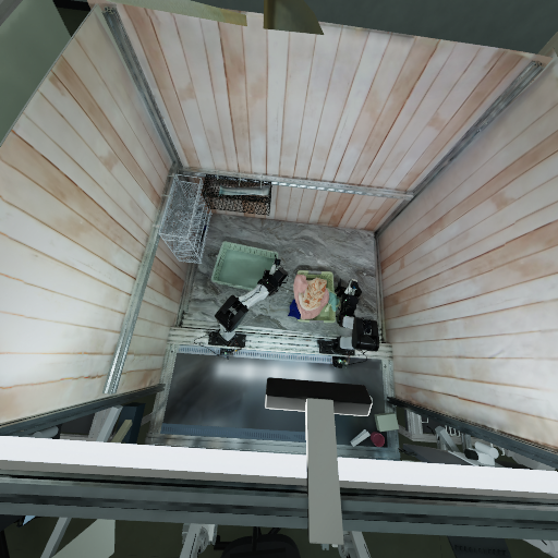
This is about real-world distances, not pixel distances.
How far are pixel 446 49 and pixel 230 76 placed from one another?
0.661 metres

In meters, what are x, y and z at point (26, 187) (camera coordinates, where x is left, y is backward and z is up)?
(0.543, -0.488, 0.196)

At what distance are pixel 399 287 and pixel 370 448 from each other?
0.843 m

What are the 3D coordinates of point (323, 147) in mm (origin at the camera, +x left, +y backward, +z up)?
(-195, -1000, 579)

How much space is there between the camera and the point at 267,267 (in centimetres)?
139.4

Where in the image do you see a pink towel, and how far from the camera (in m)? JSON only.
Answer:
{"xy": [300, 280], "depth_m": 1.258}

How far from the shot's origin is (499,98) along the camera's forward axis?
0.736 meters

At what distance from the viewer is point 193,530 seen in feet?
2.726

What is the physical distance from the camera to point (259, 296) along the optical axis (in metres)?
0.989

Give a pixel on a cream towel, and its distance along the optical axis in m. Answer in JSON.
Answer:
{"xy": [314, 293], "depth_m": 1.251}

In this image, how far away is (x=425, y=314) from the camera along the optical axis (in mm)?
1061

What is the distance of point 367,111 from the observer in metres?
0.844

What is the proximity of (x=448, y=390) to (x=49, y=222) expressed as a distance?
4.522 feet

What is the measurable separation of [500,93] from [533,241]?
1.627ft

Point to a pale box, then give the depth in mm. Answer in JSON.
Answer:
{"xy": [389, 421], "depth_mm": 1139}

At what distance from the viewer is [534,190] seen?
662mm

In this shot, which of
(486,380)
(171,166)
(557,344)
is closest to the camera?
(557,344)

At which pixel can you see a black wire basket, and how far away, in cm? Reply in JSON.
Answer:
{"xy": [240, 196], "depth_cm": 109.5}

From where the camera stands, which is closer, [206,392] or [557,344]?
[557,344]

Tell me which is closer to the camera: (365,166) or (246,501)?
(246,501)

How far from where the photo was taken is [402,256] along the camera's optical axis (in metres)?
1.278
